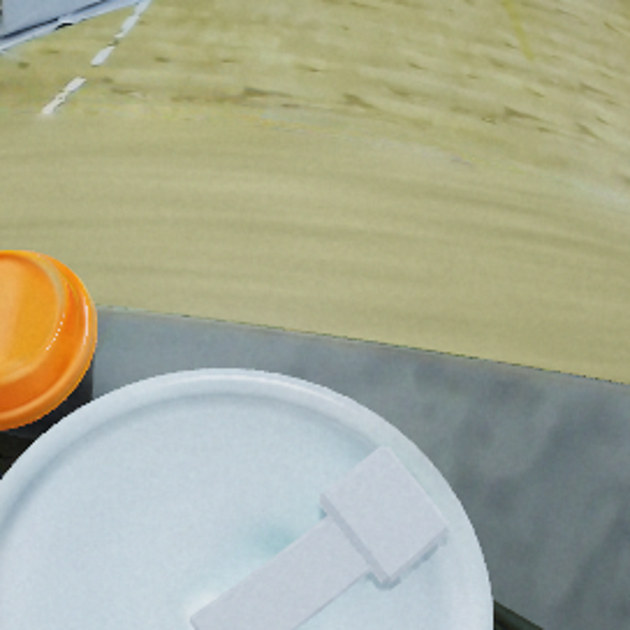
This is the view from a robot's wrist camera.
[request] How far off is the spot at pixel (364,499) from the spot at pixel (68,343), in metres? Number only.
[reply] 0.179
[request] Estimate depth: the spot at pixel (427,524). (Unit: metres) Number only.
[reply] 0.074
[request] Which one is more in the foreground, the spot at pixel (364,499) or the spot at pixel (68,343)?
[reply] spot at pixel (364,499)
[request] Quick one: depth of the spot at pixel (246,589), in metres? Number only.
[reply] 0.068
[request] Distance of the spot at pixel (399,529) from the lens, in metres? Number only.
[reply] 0.073
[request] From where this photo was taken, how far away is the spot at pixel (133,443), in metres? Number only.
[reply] 0.077
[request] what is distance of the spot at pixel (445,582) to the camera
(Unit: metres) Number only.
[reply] 0.074
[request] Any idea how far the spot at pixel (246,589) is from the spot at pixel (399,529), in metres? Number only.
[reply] 0.022
